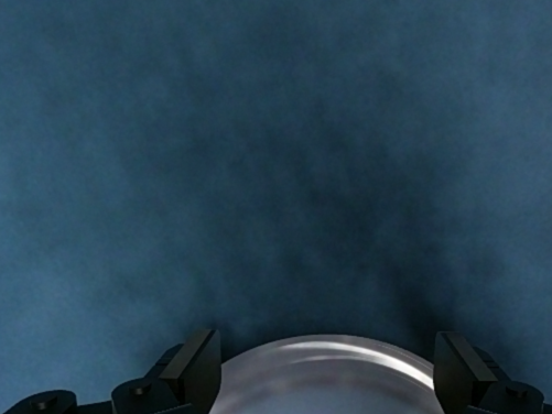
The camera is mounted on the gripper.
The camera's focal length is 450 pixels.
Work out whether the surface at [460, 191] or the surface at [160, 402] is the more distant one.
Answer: surface at [460, 191]
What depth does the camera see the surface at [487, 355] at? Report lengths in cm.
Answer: 12.7
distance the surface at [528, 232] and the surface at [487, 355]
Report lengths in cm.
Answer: 4.6
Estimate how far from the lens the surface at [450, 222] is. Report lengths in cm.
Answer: 14.6
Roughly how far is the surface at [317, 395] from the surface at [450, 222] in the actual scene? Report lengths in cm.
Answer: 7.3
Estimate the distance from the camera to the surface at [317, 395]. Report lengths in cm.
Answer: 14.2
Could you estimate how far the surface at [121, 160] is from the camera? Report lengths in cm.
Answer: 15.6
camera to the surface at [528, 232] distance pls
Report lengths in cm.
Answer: 14.4
